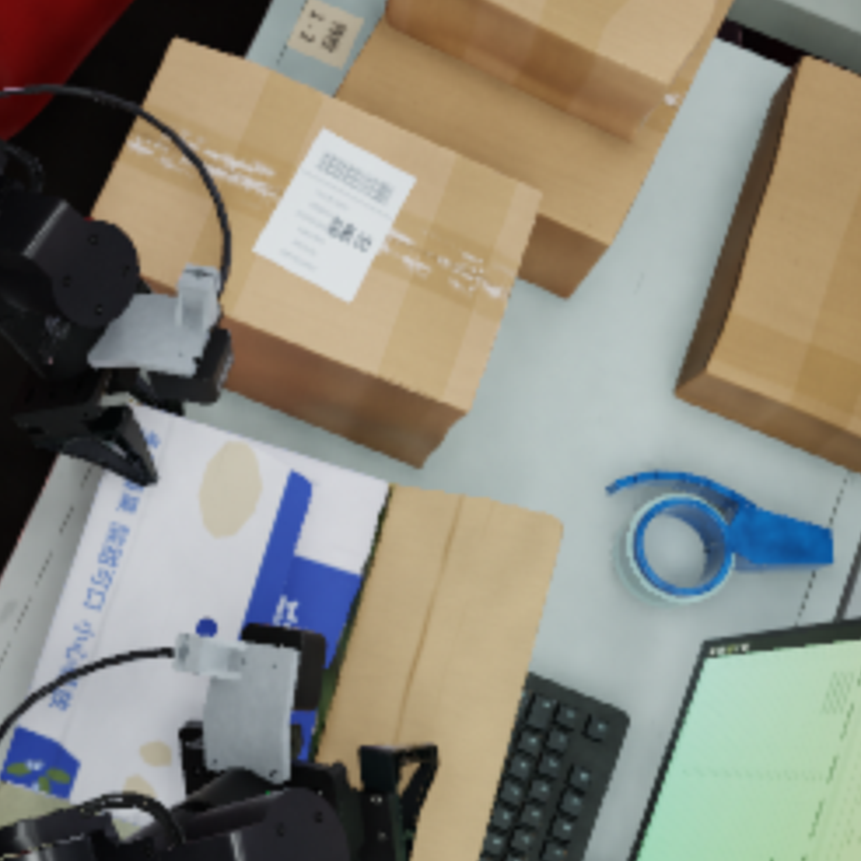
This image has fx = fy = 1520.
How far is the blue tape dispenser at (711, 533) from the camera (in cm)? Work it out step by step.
True span ≈ 14.8 cm
Endpoints: (612, 544), (811, 523)
Apparent span = √((811 − 612)² + (544 − 523)²) = 200 px
Distance from the camera = focal length × true span ÷ apparent span = 1520 × 14.8 ÷ 200 = 112.5 cm
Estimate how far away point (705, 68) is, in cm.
127.6
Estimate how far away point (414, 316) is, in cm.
100.6
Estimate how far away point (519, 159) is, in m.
1.107
